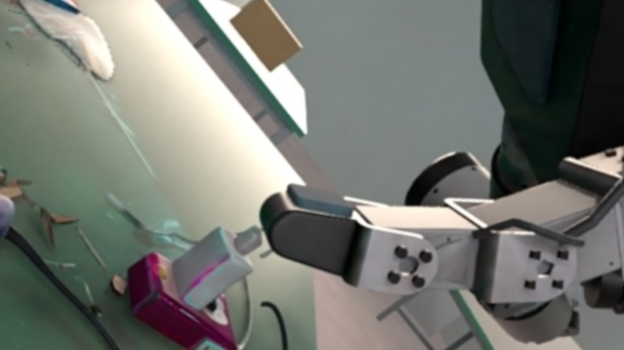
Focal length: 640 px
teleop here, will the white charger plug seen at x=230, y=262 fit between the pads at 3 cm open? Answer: Nope
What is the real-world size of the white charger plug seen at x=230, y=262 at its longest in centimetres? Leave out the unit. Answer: 8.0
